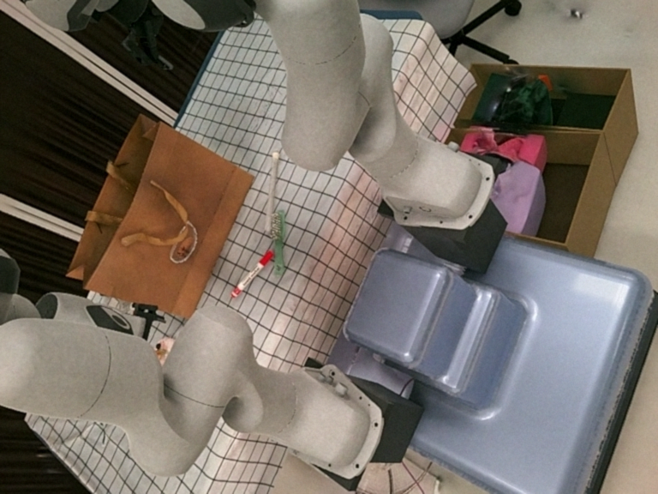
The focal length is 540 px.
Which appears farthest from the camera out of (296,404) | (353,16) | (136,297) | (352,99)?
(136,297)

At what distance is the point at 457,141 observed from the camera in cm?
162.9

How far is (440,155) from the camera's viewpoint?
99.7cm

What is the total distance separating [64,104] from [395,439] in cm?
134.0

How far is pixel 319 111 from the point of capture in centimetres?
75.5

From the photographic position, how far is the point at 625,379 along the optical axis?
1.212 metres

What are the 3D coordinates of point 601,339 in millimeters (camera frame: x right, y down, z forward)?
(583, 197, 1168)

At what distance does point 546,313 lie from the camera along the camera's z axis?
124.3cm

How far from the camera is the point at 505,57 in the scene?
1.834 m

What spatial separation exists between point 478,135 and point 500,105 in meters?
0.109

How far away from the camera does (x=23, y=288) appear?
5.702 feet

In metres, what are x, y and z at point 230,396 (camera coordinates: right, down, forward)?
(-0.143, 0.219, 0.796)

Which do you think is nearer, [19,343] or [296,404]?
[19,343]

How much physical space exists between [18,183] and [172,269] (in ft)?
2.206

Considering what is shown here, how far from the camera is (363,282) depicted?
1.108 metres

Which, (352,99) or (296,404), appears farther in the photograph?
(296,404)

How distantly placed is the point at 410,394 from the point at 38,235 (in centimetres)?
120.4
